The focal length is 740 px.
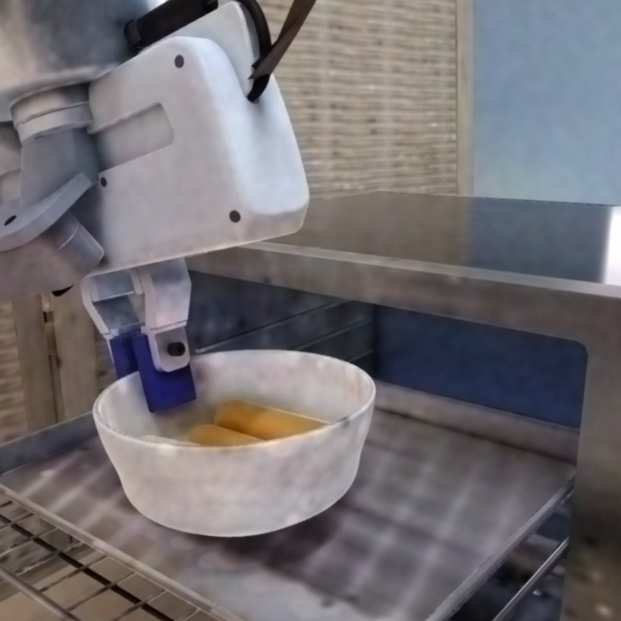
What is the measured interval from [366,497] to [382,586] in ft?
0.22

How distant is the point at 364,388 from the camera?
311 mm

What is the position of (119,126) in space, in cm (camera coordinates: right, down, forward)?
(-7.3, -7.1, 29.2)

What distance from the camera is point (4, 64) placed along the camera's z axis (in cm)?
28.7

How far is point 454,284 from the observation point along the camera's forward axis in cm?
30.8

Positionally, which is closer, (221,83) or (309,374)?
(221,83)

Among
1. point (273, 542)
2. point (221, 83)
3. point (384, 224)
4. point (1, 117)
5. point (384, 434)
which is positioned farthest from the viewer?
point (384, 224)

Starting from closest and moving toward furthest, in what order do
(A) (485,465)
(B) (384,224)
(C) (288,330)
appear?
(A) (485,465) < (B) (384,224) < (C) (288,330)

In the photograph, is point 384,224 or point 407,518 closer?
point 407,518

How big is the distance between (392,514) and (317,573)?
0.173 feet

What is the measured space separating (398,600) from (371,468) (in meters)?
0.10

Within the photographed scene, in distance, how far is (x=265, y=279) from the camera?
0.38 m

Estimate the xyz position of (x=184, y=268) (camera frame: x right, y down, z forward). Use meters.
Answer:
(-0.054, -0.018, 0.322)

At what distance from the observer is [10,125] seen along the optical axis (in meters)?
0.33

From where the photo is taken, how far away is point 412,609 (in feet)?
0.84

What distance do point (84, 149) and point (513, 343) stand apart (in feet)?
1.24

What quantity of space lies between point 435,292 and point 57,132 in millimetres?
166

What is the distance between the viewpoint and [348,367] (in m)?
0.33

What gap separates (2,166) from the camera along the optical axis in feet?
1.15

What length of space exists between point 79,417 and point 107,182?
157 mm

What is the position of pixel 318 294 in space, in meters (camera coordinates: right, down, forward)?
(0.007, -0.012, 0.589)

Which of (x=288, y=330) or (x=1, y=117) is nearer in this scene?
(x=1, y=117)

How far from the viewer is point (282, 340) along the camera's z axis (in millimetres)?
563
